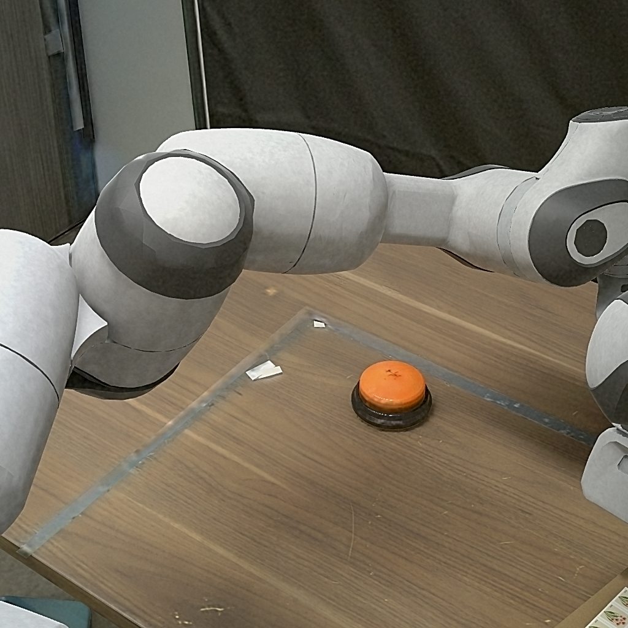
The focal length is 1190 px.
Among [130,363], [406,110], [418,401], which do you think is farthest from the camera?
[406,110]

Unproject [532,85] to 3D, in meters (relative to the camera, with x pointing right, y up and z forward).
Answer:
(0.265, 0.277, 1.448)

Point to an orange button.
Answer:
[379, 406]

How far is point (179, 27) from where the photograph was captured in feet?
8.89

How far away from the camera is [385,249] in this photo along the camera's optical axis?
5.130ft

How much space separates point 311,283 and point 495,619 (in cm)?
54.8

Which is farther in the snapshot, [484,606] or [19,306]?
[484,606]

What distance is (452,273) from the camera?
1521 mm

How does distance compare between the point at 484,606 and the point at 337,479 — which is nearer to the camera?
the point at 484,606

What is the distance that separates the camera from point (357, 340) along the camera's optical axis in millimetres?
1413

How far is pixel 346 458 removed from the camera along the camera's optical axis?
4.115 ft

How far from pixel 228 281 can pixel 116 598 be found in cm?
45.7

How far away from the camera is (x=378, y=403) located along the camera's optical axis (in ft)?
4.19

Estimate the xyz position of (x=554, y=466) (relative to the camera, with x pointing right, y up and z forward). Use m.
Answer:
(0.252, -0.159, 1.246)

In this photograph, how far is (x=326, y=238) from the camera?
893mm

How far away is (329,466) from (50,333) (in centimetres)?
56.2

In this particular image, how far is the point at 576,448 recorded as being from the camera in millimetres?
1267

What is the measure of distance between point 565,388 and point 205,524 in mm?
442
